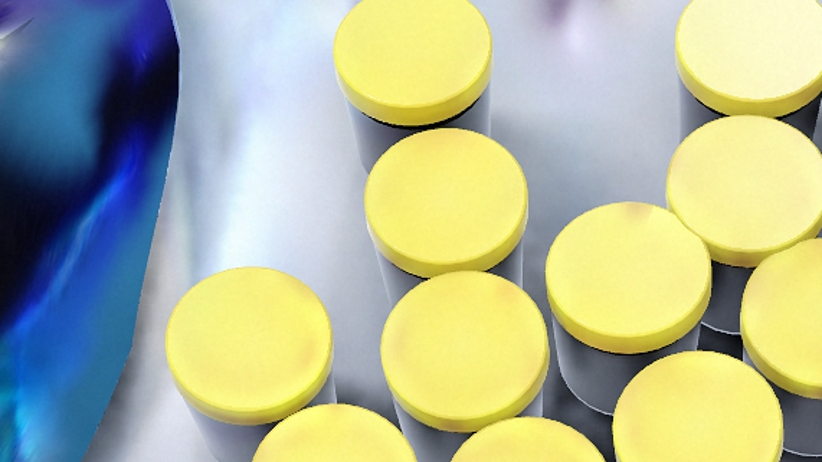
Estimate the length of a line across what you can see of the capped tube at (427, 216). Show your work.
Actual size ≈ 3.2 cm
Edge pixels: (367, 227), (528, 200)
Size in pixels = √((528 - 367)² + (227 - 200)²) = 163 px
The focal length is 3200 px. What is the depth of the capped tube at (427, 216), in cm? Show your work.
Distance from the camera = focal length × actual size / size in pixels = 3200 × 3.2 / 163 = 62.8 cm
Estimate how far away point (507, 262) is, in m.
0.632
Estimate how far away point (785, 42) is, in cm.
64.1
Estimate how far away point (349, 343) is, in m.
0.669
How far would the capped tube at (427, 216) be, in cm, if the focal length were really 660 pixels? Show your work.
Distance from the camera = focal length × actual size / size in pixels = 660 × 3.2 / 163 = 13.0 cm
